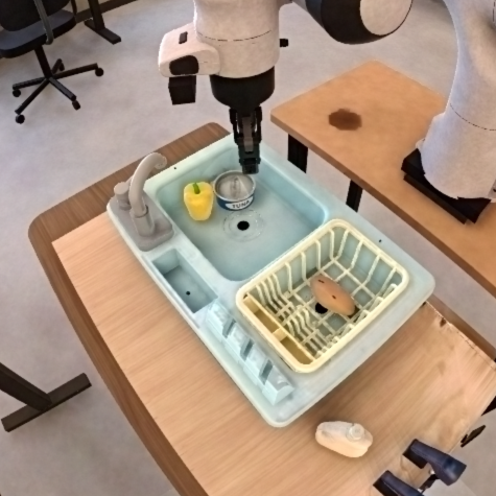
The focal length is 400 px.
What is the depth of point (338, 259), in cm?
53.2
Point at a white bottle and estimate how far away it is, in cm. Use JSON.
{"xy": [337, 431], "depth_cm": 34.2}
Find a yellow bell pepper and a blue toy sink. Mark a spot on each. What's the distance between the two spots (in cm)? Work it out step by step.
Yellow bell pepper: at (192, 196), depth ≈ 57.4 cm
Blue toy sink: at (151, 212), depth ≈ 54.6 cm
Gap in the image plane ≈ 5.8 cm
Depth gap = 57.4 - 54.6 = 2.8 cm
Total distance = sqrt(gap in the image plane^2 + depth gap^2) = sqrt(5.8^2 + 2.8^2) = 6.4 cm
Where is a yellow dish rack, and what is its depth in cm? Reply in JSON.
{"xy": [278, 334], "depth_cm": 42.5}
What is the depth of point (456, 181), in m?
0.57
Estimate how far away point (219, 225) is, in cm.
60.3
